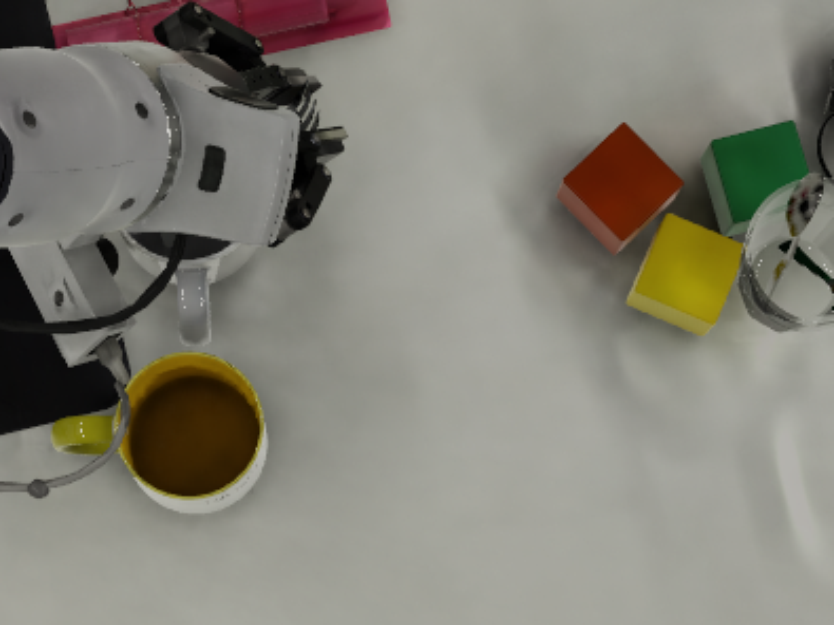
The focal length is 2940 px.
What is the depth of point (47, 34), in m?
1.73
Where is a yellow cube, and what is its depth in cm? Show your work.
Pixel: (693, 267)
Opposite edges: (646, 257), (728, 292)
Size in pixels = √((728 − 646)² + (292 − 257)²) = 89 px
Actual size ≈ 5.0 cm
Depth = focal length × actual size / size in pixels = 2940 × 5.0 / 89 = 165.2 cm
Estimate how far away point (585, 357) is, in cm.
169.8
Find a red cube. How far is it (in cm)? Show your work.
Pixel: (621, 197)
Opposite edges: (586, 156), (652, 221)
Size in pixels = √((652 − 586)² + (221 − 156)²) = 93 px
Actual size ≈ 5.3 cm
Depth = focal length × actual size / size in pixels = 2940 × 5.3 / 93 = 167.5 cm
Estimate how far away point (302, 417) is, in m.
1.70
